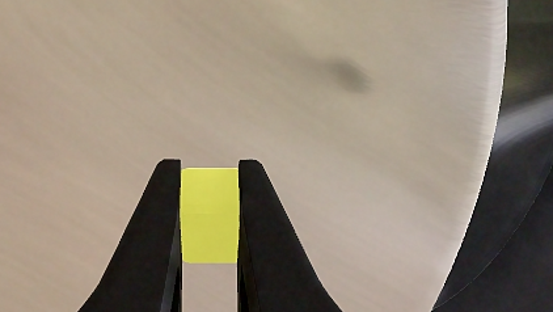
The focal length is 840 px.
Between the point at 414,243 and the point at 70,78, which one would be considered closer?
the point at 414,243

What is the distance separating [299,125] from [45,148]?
0.367 ft

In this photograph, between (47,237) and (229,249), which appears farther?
(47,237)

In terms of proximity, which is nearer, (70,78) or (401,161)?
(401,161)

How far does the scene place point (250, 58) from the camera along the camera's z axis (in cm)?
26.5

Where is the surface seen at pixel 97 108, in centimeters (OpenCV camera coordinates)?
(-6.6, -1.8, 31.0)

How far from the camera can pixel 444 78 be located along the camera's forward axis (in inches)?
8.65

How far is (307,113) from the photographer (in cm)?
25.2

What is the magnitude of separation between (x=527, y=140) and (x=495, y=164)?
20 millimetres

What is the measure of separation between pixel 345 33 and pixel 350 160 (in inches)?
1.42

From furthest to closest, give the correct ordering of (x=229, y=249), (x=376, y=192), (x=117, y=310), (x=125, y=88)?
1. (x=125, y=88)
2. (x=376, y=192)
3. (x=229, y=249)
4. (x=117, y=310)

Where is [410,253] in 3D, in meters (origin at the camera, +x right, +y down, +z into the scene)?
(0.035, 0.026, 0.228)

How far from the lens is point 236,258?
13.2 cm

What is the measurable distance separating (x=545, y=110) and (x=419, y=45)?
0.769 feet

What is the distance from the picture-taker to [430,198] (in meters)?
0.227

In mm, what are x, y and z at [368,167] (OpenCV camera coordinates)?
(26, 3, 239)

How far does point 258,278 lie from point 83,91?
23.3 centimetres

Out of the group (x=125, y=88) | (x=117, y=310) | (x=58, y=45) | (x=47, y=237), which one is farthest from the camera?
(x=58, y=45)

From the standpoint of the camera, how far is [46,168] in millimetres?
307

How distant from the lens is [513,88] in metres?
0.440

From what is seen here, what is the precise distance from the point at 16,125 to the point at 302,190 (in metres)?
0.137

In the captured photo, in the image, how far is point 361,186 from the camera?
0.787 ft

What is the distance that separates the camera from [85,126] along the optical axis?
31.0 cm
